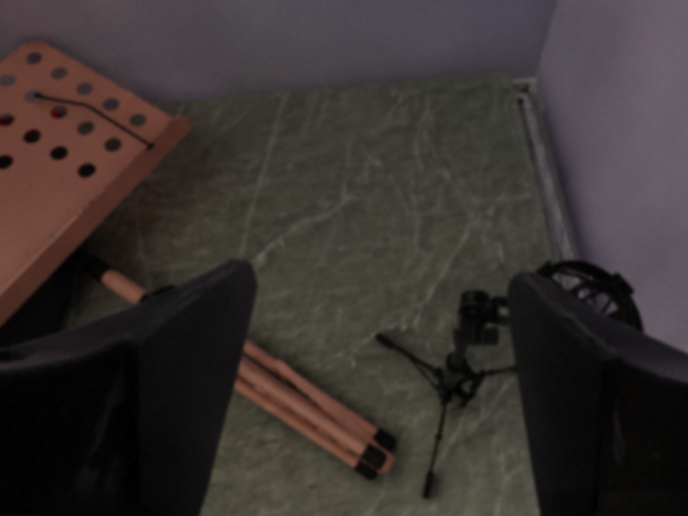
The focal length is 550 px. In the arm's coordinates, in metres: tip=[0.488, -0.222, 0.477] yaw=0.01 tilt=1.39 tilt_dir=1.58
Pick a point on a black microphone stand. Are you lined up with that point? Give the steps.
Black microphone stand: pixel (473, 331)
Going straight down, the gripper lands at: (398, 452)
Offset right in the picture ≈ 0.049 m
Offset up in the picture ≈ 0.045 m
Picture right, in the arm's axes = (cos(yaw), sin(yaw)) = (cos(0.01), sin(0.01)) = (1.000, 0.010)
Picture up, in the arm's axes = (-sin(yaw), cos(yaw)) = (-0.010, 1.000)
Move = offset right · picture right + offset up · picture up = 0.049 · (1.000, 0.010) + 0.045 · (-0.010, 1.000) = (0.049, 0.045) m
New position = tip + move = (0.488, -0.222) + (0.049, 0.045) = (0.537, -0.177) m
Distance to move = √(0.049² + 0.045²) = 0.067 m
Lined up (within 0.02 m)? 0.067 ≥ 0.02, so no
